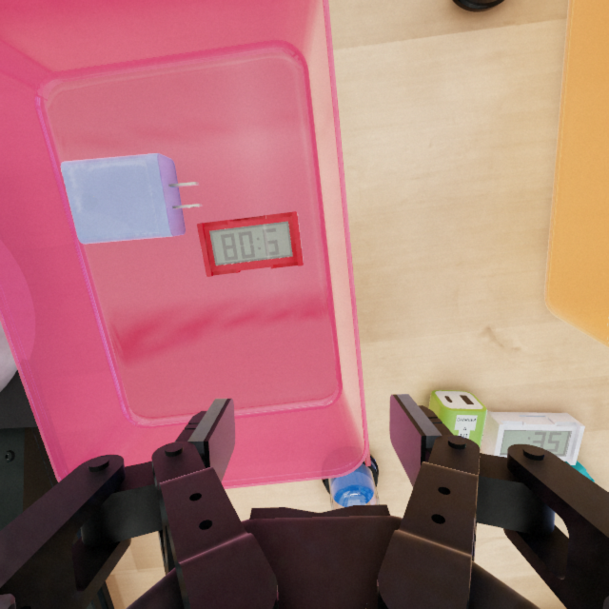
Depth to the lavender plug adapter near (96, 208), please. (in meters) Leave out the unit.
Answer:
0.200
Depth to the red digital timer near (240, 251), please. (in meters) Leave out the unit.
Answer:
0.219
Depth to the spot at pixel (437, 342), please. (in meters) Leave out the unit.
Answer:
0.253
